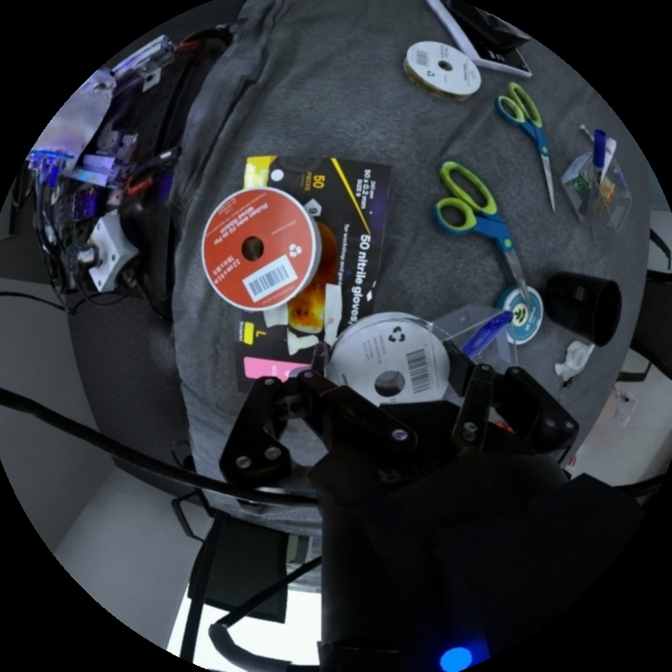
Question: The red ribbon spool at (x=271, y=219) and pixel (x=263, y=109): which one is nearer to the camera?
Answer: The red ribbon spool at (x=271, y=219).

Question: Pixel (x=535, y=368) and the black mug at (x=568, y=310): which one is nearer to the camera?
Answer: The black mug at (x=568, y=310).

Question: Pixel (x=299, y=241) and pixel (x=351, y=236): which one is nearer to the camera?
Answer: Pixel (x=299, y=241).

Question: So how far away from us is pixel (x=326, y=65) in this picture?
Answer: 17.1 centimeters.

Question: I need to know if pixel (x=157, y=170) is closer than 8 centimeters to the camera.
Answer: No.

